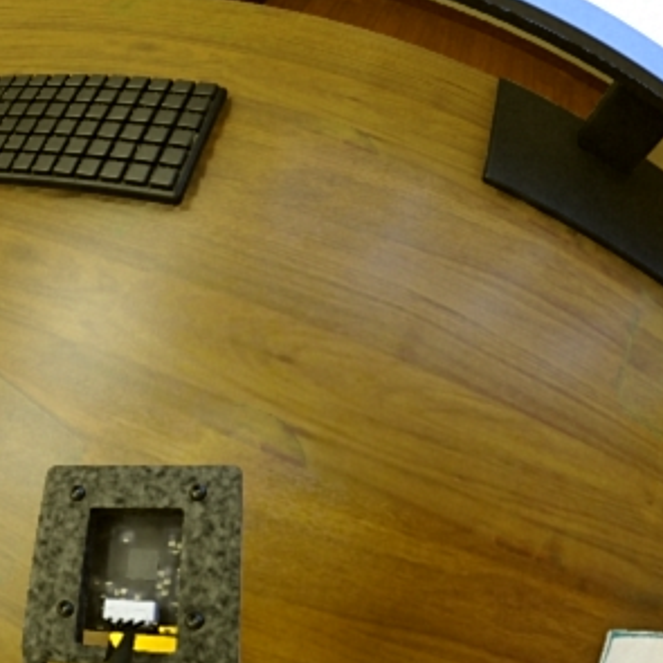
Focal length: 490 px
- which farther the spot at pixel [340, 61] vs the keyboard near [3, 126]: The spot at pixel [340, 61].
- which farther the spot at pixel [497, 596] vs the spot at pixel [10, 149]: The spot at pixel [10, 149].
- which farther the spot at pixel [488, 77] vs the spot at pixel [509, 443]: The spot at pixel [488, 77].
- which farther the spot at pixel [228, 504] vs the spot at pixel [392, 387]: The spot at pixel [392, 387].
- estimated 3D distance, the keyboard near [3, 126] to the spot at pixel [392, 387]: 14 in.
- Distance (the spot at pixel [10, 149], the spot at pixel [488, 77]): 17 in.
- true distance the spot at pixel [497, 596] to the spot at pixel [509, 443]: 4 in.
